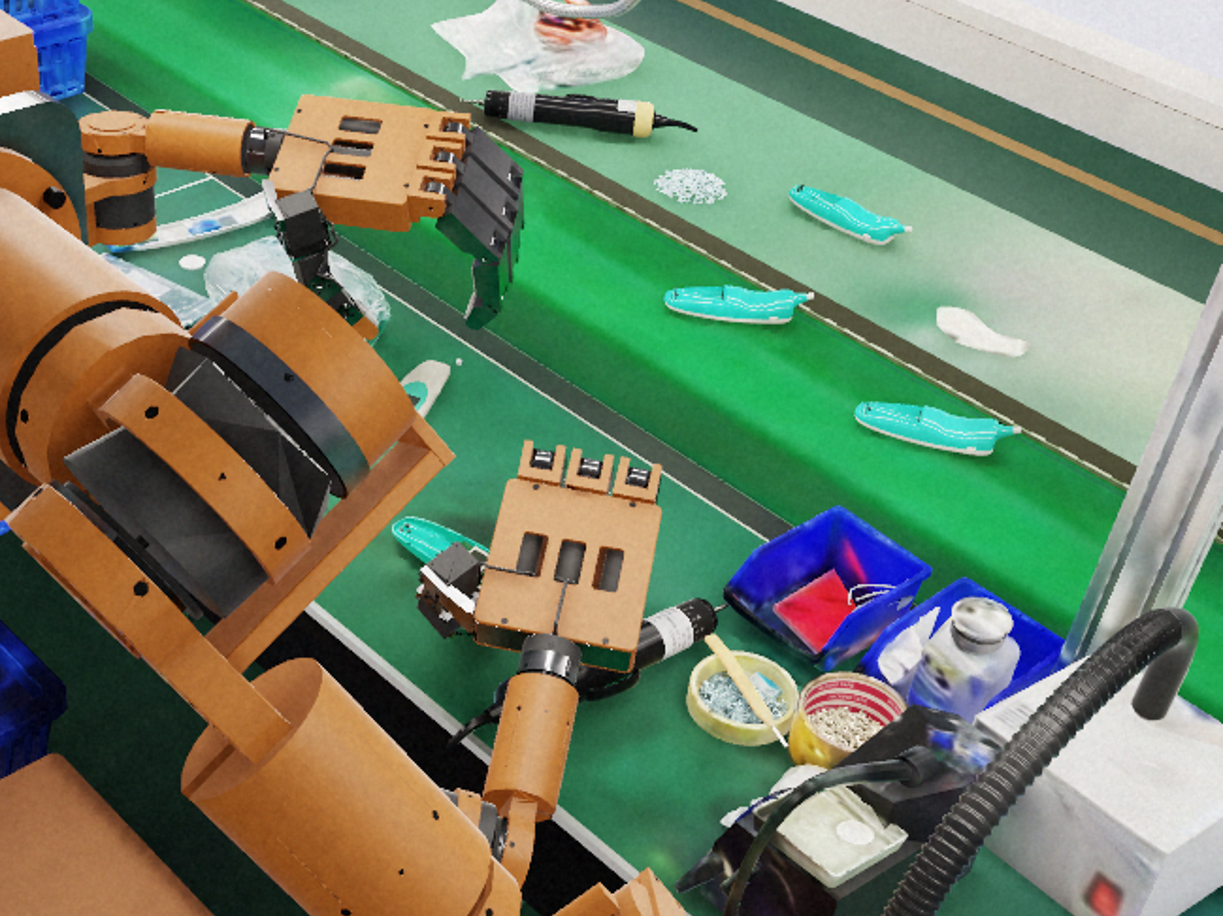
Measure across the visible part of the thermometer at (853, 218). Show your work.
Actual size ≈ 13.4 cm
Endpoints: (789, 190), (894, 236)
Size in pixels = √((894 − 789)² + (236 − 190)²) = 115 px
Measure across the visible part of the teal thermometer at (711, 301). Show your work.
Actual size ≈ 13.0 cm
Endpoints: (665, 298), (793, 308)
Size in pixels = √((793 − 665)² + (308 − 298)²) = 128 px
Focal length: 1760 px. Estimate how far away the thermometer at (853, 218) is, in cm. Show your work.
Depth = focal length × actual size ÷ size in pixels = 1760 × 13.4 ÷ 115 = 205.1 cm
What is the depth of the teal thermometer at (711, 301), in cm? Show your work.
Depth = focal length × actual size ÷ size in pixels = 1760 × 13.0 ÷ 128 = 178.8 cm
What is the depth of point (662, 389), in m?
1.705
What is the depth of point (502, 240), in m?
1.540
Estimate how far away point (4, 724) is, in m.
1.873
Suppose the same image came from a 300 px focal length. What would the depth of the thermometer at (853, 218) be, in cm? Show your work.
Depth = focal length × actual size ÷ size in pixels = 300 × 13.4 ÷ 115 = 35.0 cm
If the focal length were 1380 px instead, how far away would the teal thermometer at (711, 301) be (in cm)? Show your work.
Depth = focal length × actual size ÷ size in pixels = 1380 × 13.0 ÷ 128 = 140.2 cm
